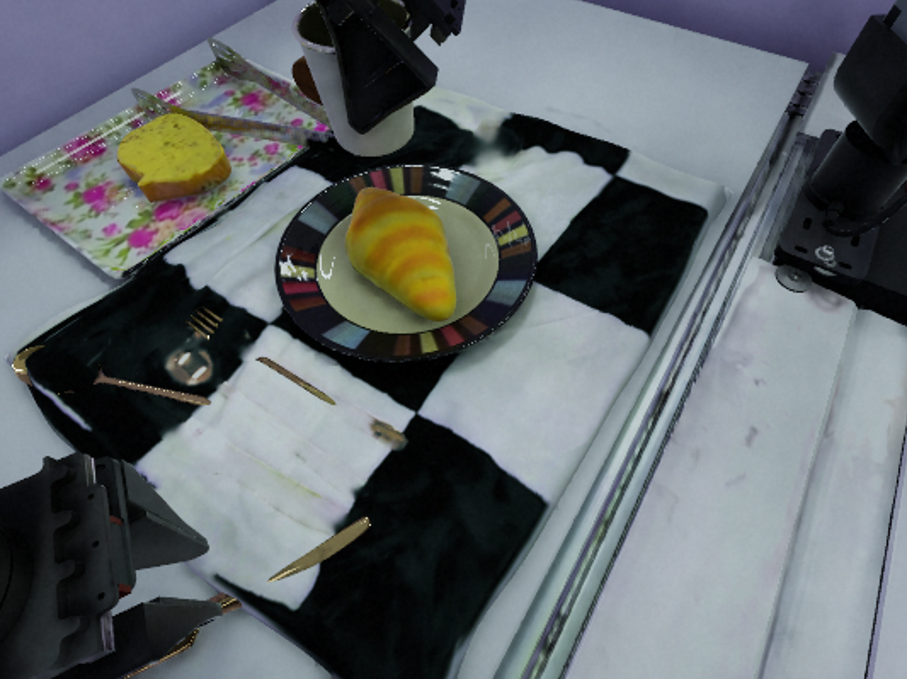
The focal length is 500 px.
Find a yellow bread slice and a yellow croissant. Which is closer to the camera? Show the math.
Yellow bread slice: at (171, 167), depth ~ 48.6 cm
Yellow croissant: at (422, 266), depth ~ 39.0 cm
Comparison: 39.0 < 48.6
Closer: yellow croissant
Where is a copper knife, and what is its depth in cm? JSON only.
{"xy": [293, 567], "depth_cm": 31.2}
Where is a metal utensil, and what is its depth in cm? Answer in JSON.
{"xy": [123, 383], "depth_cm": 37.9}
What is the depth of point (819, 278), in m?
0.435
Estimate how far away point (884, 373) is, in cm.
38.7
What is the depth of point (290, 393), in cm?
37.7
